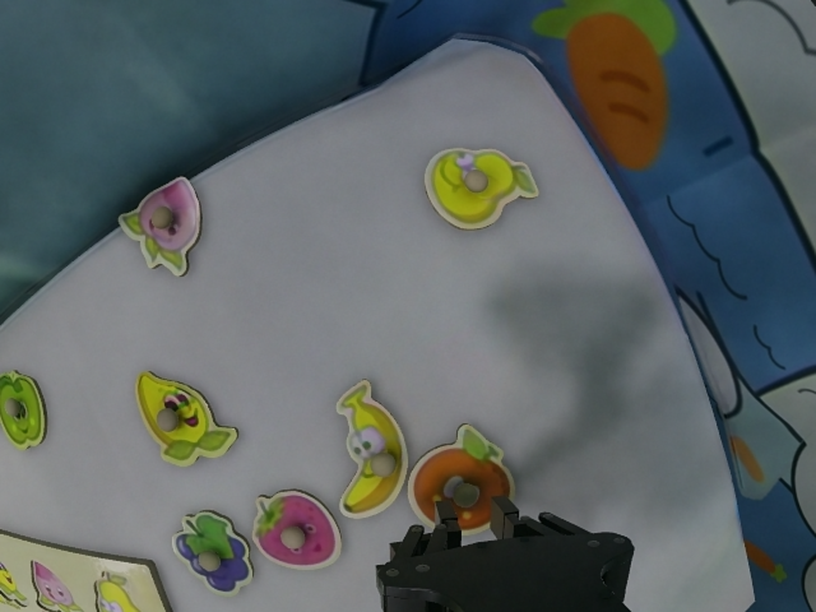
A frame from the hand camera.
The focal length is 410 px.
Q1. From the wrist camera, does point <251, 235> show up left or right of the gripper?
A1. left

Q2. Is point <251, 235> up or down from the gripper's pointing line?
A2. For pointing at point <251, 235>, the required vertical shift in gripper coordinates is up.

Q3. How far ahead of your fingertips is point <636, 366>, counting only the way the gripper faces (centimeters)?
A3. Still 2.8 centimeters.

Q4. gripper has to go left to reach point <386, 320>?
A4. Yes

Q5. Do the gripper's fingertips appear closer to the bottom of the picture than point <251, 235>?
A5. Yes.

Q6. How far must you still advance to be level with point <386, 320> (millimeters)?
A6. About 28 millimeters, forward only.

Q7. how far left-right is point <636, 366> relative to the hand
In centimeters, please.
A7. 10.8 centimeters to the right to line up with point <636, 366>.

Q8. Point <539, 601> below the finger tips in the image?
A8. Yes.

